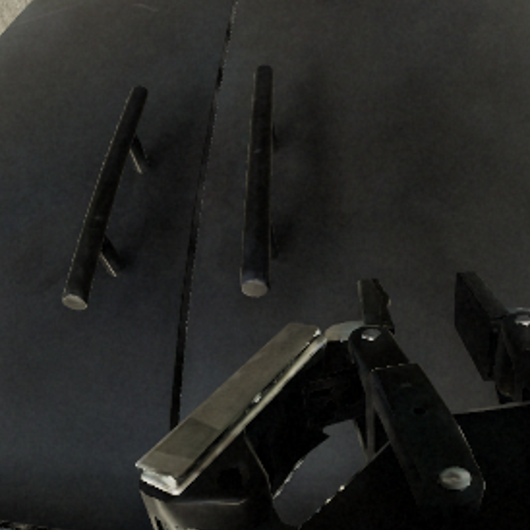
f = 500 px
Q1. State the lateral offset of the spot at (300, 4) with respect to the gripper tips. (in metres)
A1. 0.048 metres left, roughly.

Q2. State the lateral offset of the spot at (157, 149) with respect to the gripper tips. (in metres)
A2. 0.134 metres left, roughly.

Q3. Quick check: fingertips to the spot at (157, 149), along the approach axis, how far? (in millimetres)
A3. Around 148 millimetres forward.

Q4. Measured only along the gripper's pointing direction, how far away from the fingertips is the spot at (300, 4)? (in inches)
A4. 12.0 inches.

